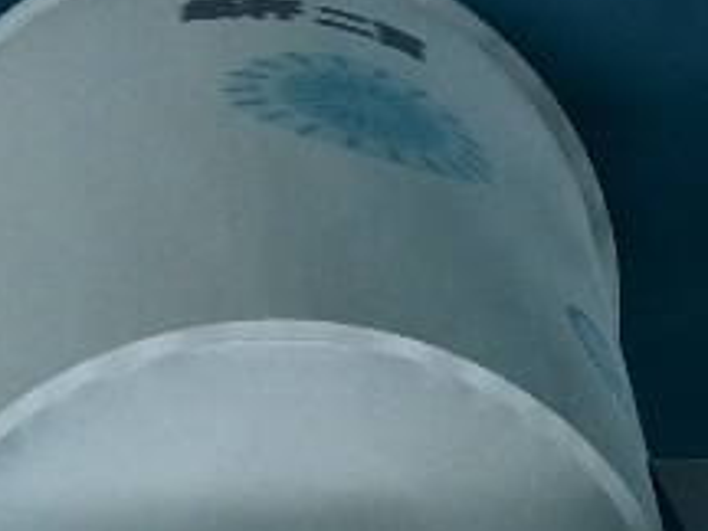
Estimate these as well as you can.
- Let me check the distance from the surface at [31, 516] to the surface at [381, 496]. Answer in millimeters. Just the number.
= 21
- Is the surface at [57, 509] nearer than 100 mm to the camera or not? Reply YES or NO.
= NO
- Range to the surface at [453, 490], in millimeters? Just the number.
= 140
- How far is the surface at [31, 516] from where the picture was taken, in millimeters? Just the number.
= 138
